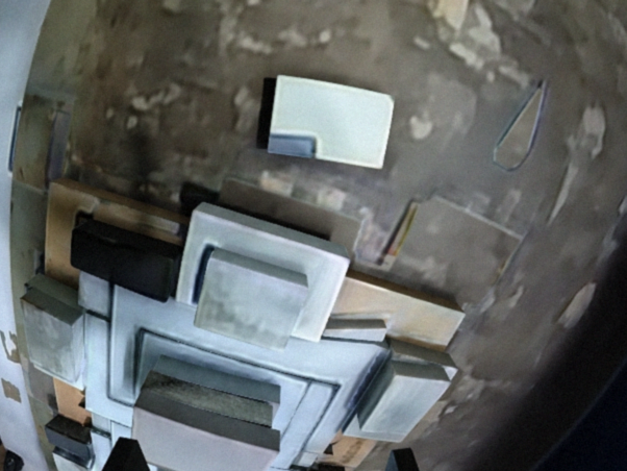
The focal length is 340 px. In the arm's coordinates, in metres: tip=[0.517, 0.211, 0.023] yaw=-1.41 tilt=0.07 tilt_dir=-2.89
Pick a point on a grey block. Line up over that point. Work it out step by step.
Grey block: pixel (175, 450)
Spot straight below the gripper: (271, 339)
Offset right in the picture ~ -0.056 m
Offset up in the picture ~ -0.061 m
Picture right, in the arm's axes = (cos(yaw), sin(yaw)) = (cos(-1.41), sin(-1.41)) = (0.160, -0.987)
Picture up, in the arm's axes = (-sin(yaw), cos(yaw)) = (0.987, 0.160)
Move = offset right * picture right + offset up * picture up = -0.056 * (0.160, -0.987) + (-0.061) * (0.987, 0.160) = (-0.069, 0.046) m
Target = tip + move = (0.517, 0.211) + (-0.069, 0.046) = (0.448, 0.257) m
Length of the move = sqrt((-0.069)**2 + 0.046**2) = 0.083 m
Lined up already (within 0.02 m)? 0.083 >= 0.02, so no
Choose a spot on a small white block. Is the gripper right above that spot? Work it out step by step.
Small white block: pixel (337, 137)
Spot straight below the gripper: (271, 339)
Offset right in the picture ~ 0.034 m
Offset up in the picture ~ 0.100 m
Picture right, in the arm's axes = (cos(yaw), sin(yaw)) = (cos(-1.41), sin(-1.41)) = (0.160, -0.987)
Picture up, in the arm's axes = (-sin(yaw), cos(yaw)) = (0.987, 0.160)
Move = offset right * picture right + offset up * picture up = 0.034 * (0.160, -0.987) + 0.100 * (0.987, 0.160) = (0.104, -0.018) m
Target = tip + move = (0.517, 0.211) + (0.104, -0.018) = (0.621, 0.193) m
Length of the move = sqrt(0.104**2 + (-0.018)**2) = 0.106 m
Lined up (within 0.02 m)? 0.106 >= 0.02, so no
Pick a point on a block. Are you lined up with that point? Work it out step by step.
Block: pixel (266, 391)
Spot straight below the gripper: (271, 339)
Offset right in the picture ~ -0.006 m
Offset up in the picture ~ -0.049 m
Picture right, in the arm's axes = (cos(yaw), sin(yaw)) = (cos(-1.41), sin(-1.41)) = (0.160, -0.987)
Picture up, in the arm's axes = (-sin(yaw), cos(yaw)) = (0.987, 0.160)
Move = offset right * picture right + offset up * picture up = -0.006 * (0.160, -0.987) + (-0.049) * (0.987, 0.160) = (-0.049, -0.002) m
Target = tip + move = (0.517, 0.211) + (-0.049, -0.002) = (0.468, 0.209) m
Length of the move = sqrt((-0.049)**2 + (-0.002)**2) = 0.049 m
Lined up (within 0.02 m)? 0.049 >= 0.02, so no
